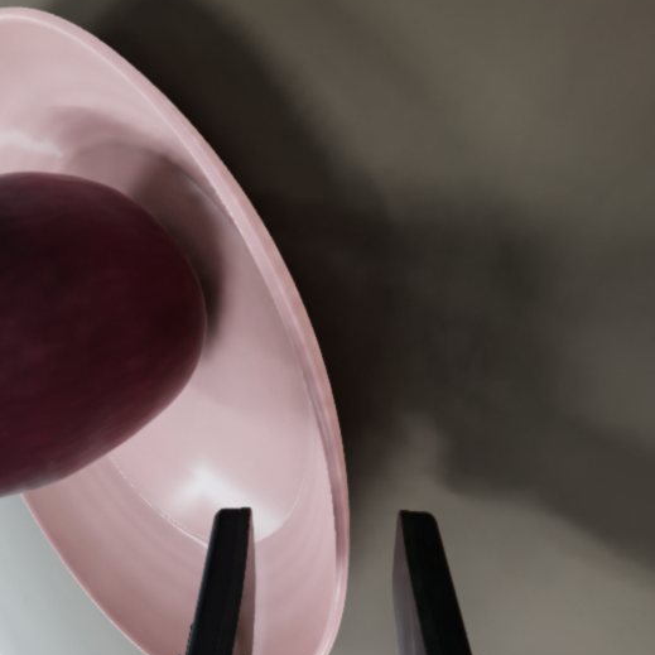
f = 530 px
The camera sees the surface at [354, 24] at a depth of 0.097 m.
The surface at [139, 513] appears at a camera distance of 0.208 m.
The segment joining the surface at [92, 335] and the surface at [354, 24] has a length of 0.077 m.
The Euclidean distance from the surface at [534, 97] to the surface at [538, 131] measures 0.005 m.
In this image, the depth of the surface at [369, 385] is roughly 0.124 m.
